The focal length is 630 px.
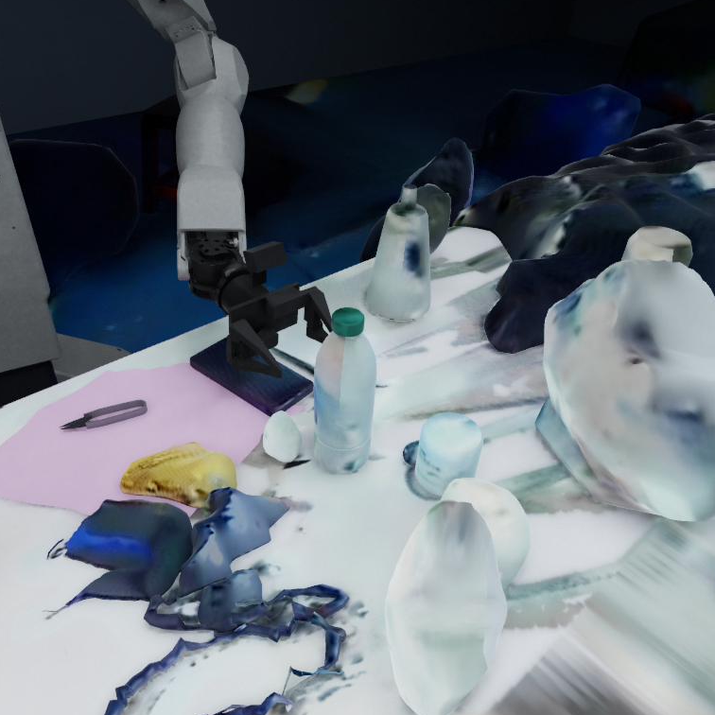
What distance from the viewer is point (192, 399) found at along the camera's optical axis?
83.5 centimetres

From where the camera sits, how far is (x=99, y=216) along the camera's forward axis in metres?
2.421

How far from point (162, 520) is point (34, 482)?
17.9 cm

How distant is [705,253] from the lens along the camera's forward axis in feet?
3.450

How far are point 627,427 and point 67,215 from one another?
2245 mm

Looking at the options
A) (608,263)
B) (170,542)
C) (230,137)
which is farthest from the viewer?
(608,263)

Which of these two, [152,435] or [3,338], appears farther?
[3,338]

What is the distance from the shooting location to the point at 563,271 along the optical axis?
99.7cm

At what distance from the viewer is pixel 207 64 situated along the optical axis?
1023 mm

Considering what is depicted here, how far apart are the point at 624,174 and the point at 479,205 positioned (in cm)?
29.1

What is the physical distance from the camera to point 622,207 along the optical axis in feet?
3.525

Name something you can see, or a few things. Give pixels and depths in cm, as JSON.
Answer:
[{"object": "water bottle", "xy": [353, 396], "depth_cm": 67.1}, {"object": "pale blue cylinder", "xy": [450, 433], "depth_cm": 70.3}]

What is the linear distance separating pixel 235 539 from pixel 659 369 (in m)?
0.469

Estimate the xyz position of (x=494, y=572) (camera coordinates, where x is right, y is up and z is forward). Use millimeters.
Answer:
(118, -186, 544)

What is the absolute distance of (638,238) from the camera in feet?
2.866

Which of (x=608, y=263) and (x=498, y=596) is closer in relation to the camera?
(x=498, y=596)

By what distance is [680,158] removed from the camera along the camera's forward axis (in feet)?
4.150

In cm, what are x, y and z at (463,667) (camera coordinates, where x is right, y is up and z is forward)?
(8.7, -25.2, 51.2)
